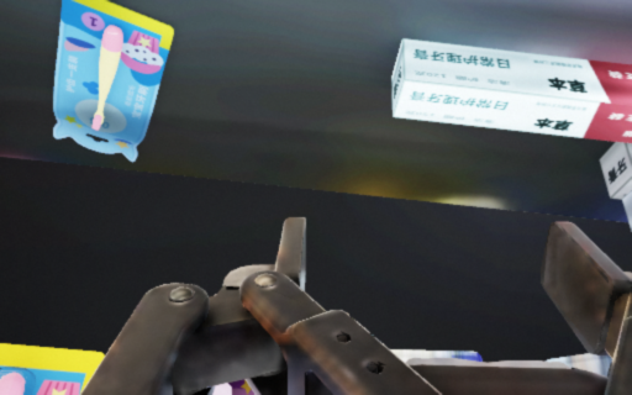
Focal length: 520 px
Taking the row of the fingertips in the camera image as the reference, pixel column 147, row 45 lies above it.
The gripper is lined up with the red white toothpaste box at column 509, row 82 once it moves 10.3 centimetres right and 1.1 centimetres up.
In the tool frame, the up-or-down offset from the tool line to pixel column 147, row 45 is 3.3 centimetres up.
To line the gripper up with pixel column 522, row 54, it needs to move 11.9 centimetres right.
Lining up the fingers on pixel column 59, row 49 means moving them 25.7 centimetres left and 2.8 centimetres up.
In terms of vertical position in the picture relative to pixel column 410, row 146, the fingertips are further down.
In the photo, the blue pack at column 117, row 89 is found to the left of the gripper.
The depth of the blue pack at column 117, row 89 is 47.0 centimetres.
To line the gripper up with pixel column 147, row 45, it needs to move 18.0 centimetres left.
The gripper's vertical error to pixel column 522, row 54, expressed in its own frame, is 2.7 centimetres up.
